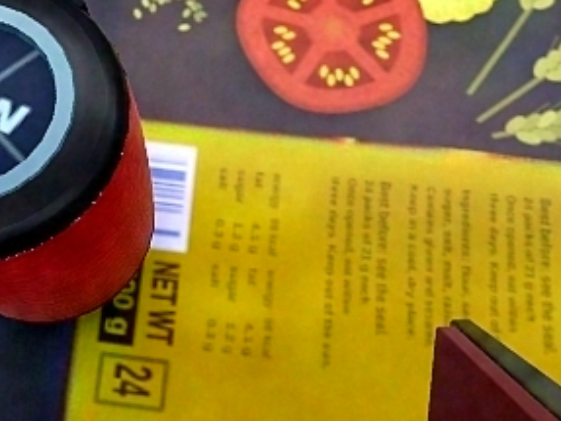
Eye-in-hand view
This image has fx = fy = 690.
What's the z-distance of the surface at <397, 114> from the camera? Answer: Its depth is about 0.262 metres.
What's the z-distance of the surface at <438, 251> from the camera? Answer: Its depth is about 0.247 metres.
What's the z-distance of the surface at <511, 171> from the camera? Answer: Its depth is about 0.259 metres.
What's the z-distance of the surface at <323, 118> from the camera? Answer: Its depth is about 0.259 metres.
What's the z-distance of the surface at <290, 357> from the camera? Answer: Its depth is about 0.230 metres.
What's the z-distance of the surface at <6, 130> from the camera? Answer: Its depth is about 0.153 metres.
